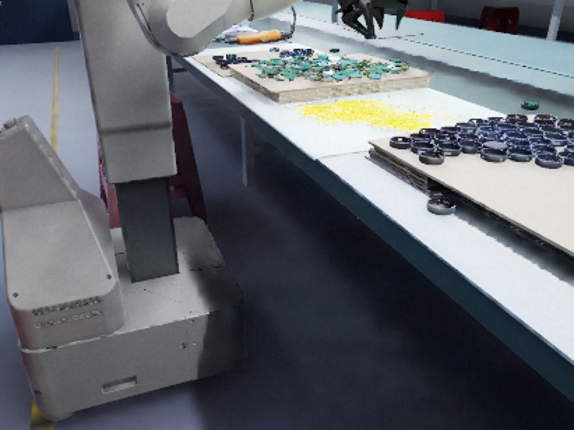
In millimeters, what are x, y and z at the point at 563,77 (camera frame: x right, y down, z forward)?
(643, -320, 1208)

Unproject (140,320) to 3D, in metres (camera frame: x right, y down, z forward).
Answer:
(-0.327, 0.235, 1.109)

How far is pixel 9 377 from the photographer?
1279 mm

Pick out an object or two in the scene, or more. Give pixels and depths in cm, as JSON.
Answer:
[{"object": "cardboard sheet", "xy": [307, 87], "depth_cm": 96.8}, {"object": "orange electric screwdriver", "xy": [275, 35], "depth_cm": 167.6}]

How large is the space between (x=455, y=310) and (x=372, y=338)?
303mm

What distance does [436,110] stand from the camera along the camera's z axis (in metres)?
0.92

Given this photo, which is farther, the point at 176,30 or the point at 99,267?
the point at 99,267

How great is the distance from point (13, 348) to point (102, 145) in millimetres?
716

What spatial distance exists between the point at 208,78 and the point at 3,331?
95.0 centimetres

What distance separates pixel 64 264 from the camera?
1039 millimetres

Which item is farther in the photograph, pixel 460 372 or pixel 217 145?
pixel 217 145

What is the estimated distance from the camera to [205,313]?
3.720 feet

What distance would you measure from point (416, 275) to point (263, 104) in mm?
988

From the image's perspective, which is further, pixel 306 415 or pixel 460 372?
pixel 460 372

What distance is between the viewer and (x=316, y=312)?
5.046 ft

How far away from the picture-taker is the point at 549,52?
1.51 metres

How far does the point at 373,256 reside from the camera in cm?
183.2

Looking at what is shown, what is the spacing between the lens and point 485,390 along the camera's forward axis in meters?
1.27
